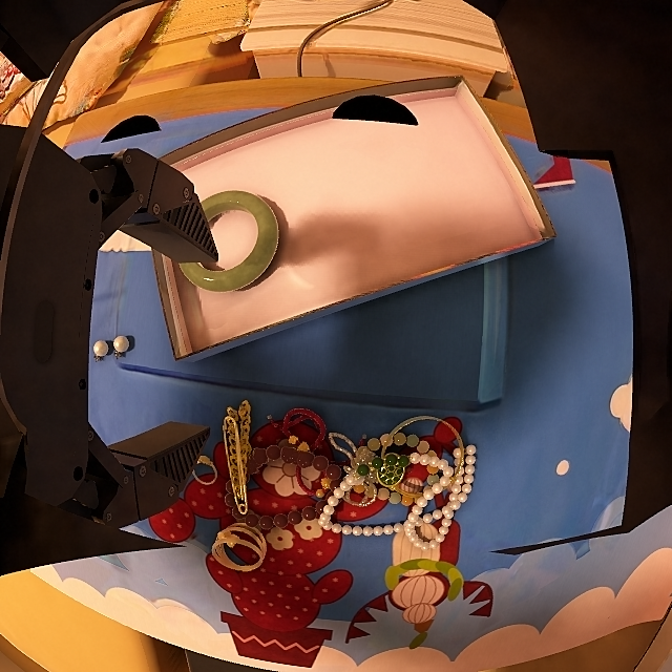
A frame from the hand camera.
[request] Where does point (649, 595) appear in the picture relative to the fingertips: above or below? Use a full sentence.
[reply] Point (649, 595) appears below the fingertips in the picture.
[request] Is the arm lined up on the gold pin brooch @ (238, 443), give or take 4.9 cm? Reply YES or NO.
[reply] NO
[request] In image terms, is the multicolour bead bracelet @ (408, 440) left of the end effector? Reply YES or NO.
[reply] NO
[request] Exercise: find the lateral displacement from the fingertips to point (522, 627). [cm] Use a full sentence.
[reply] Laterally, point (522, 627) lies away from the gripper tips by 26.8 cm to the right.
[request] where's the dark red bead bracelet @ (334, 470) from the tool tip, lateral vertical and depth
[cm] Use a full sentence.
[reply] In the tool frame, the dark red bead bracelet @ (334, 470) is offset from the fingertips by 8.0 cm to the right, 8.6 cm down and 2.6 cm forward.
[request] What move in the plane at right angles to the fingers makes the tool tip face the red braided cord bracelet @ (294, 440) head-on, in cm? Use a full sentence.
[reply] The gripper is lined up with the red braided cord bracelet @ (294, 440) once it moves 5.2 cm to the right and 6.8 cm down.
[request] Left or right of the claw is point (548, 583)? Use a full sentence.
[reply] For alignment with point (548, 583), the direction of travel is right.
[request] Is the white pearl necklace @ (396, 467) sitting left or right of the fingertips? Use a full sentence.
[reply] Relative to my fingers, the white pearl necklace is on my right.
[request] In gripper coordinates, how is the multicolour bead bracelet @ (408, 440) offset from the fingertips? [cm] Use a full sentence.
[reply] Go 13.3 cm to the right, 6.7 cm down and 3.5 cm forward.
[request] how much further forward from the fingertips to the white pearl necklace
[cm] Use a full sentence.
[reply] The along-axis distance from the fingertips to the white pearl necklace works out to 2.4 cm.
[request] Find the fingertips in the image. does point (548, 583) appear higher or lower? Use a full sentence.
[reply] In the image, point (548, 583) appears lower than the fingertips.
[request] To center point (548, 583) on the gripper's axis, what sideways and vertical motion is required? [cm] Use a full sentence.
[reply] The gripper should go 28.4 cm to the right and 23.0 cm down.
